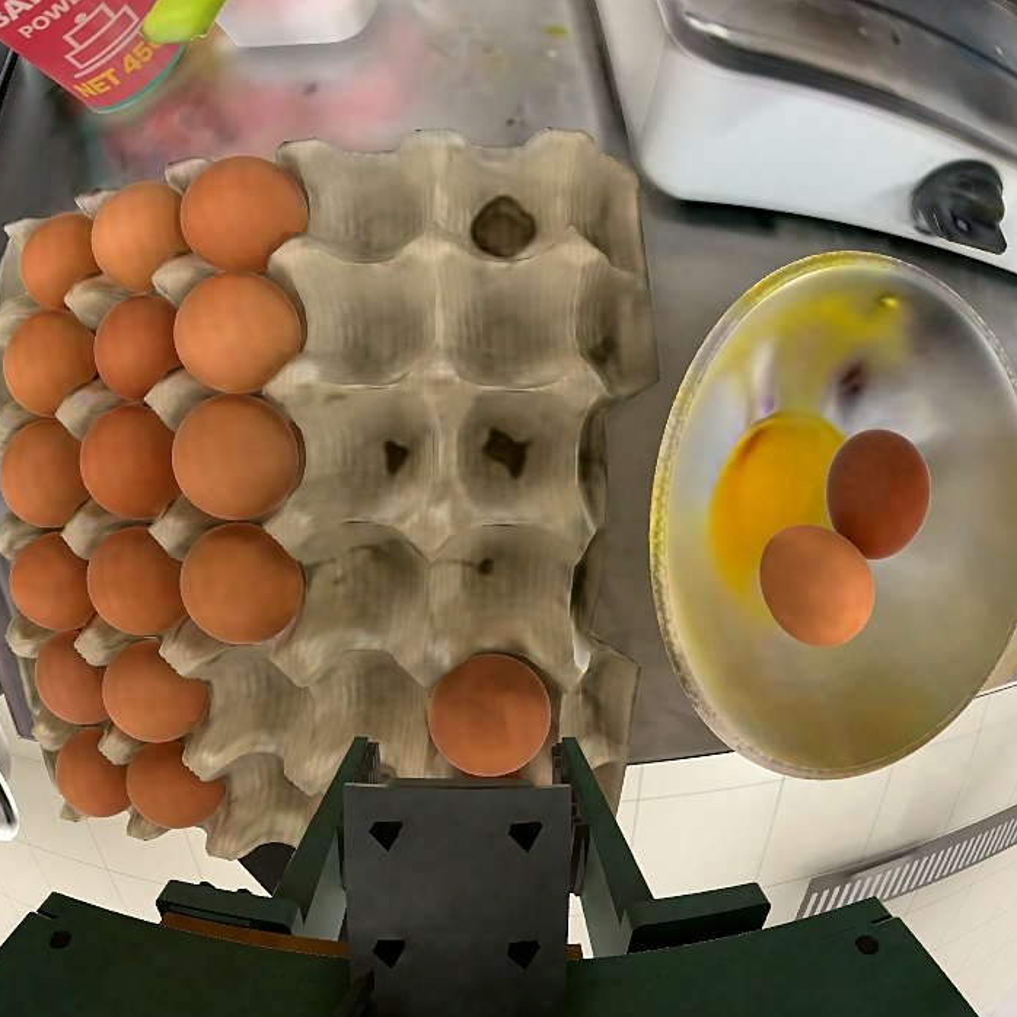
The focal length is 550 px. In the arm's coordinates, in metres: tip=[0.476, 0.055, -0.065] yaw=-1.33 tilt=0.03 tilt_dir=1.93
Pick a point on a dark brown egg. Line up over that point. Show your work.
Dark brown egg: pixel (888, 487)
Spot straight below the gripper: (467, 741)
Gap right in the picture ~ 0.159 m
Gap up in the picture ~ 0.090 m
Picture right, in the arm's axes = (cos(yaw), sin(yaw)) = (cos(-1.33), sin(-1.33)) = (0.238, -0.971)
Picture up, in the arm's axes = (-sin(yaw), cos(yaw)) = (0.971, 0.238)
Move = gap right * picture right + gap up * picture up = 0.159 * (0.238, -0.971) + 0.090 * (0.971, 0.238) = (0.125, -0.133) m
New position = tip + move = (0.476, 0.055) + (0.125, -0.133) = (0.601, -0.078) m
Length of the move = sqrt(0.125**2 + (-0.133)**2) = 0.183 m
Lined up before moving (within 0.02 m)? 0.183 >= 0.02, so no
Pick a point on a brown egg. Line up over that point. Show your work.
Brown egg: pixel (228, 316)
Spot straight below the gripper: (467, 741)
Gap right in the picture ~ -0.079 m
Gap up in the picture ~ 0.142 m
Picture right, in the arm's axes = (cos(yaw), sin(yaw)) = (cos(-1.33), sin(-1.33)) = (0.238, -0.971)
Picture up, in the arm's axes = (-sin(yaw), cos(yaw)) = (0.971, 0.238)
Move = gap right * picture right + gap up * picture up = -0.079 * (0.238, -0.971) + 0.142 * (0.971, 0.238) = (0.119, 0.111) m
New position = tip + move = (0.476, 0.055) + (0.119, 0.111) = (0.595, 0.166) m
Length of the move = sqrt(0.119**2 + 0.111**2) = 0.163 m
Lined up before moving (within 0.02 m)? 0.163 >= 0.02, so no
